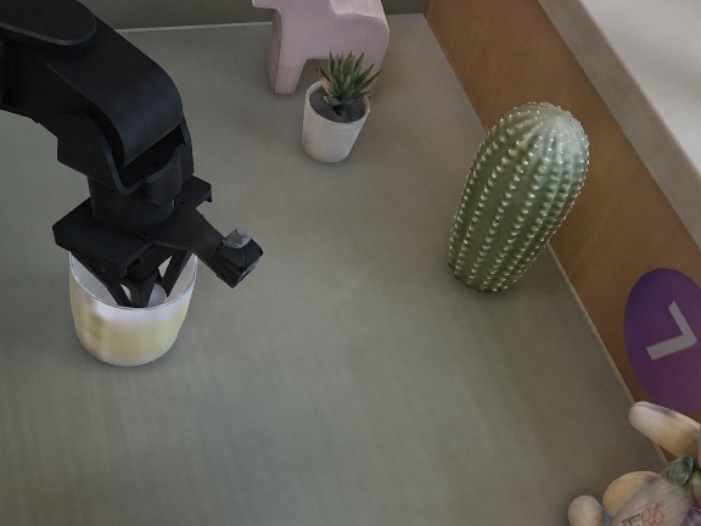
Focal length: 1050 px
> I'd like to know the distance between pixel (523, 263) and the small potted succulent at (332, 134). Roughly is fine.
8 inches
> In terms of distance to the camera, which is greater: the small potted succulent at (332, 134) or pixel (150, 348)?
the small potted succulent at (332, 134)
> What depth would a depth sensor at the camera report for pixel (556, 147)? Roughly is fine.
32 inches
> Is distance camera to pixel (167, 182) smaller than 70 inches?
yes
> From where this photo was taken, how far away is pixel (97, 87)? Roughly is fine.
26 inches
